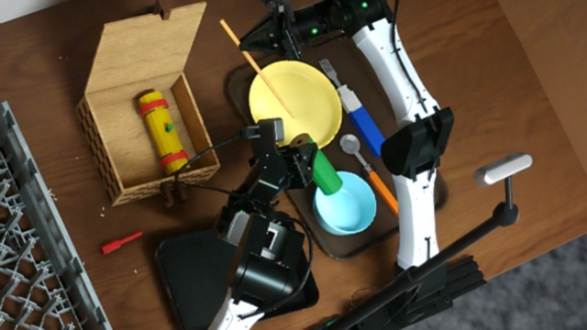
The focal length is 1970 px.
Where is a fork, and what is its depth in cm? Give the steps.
Position in the image: (352, 101)
Opposite edges: (322, 60), (354, 109)
Apparent size = √((354 - 322)² + (109 - 60)²) = 59 px
Real size ≈ 11.5 cm
Distance from the camera = focal length × real size / apparent size = 1970 × 11.5 / 59 = 384.0 cm
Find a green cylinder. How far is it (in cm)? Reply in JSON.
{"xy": [323, 175], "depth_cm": 349.7}
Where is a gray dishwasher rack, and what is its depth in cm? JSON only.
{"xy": [28, 203], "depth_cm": 336.3}
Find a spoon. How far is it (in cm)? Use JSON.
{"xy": [346, 140], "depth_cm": 367.6}
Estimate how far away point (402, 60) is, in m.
3.26
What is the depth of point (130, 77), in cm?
346.7
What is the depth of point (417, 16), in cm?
384.9
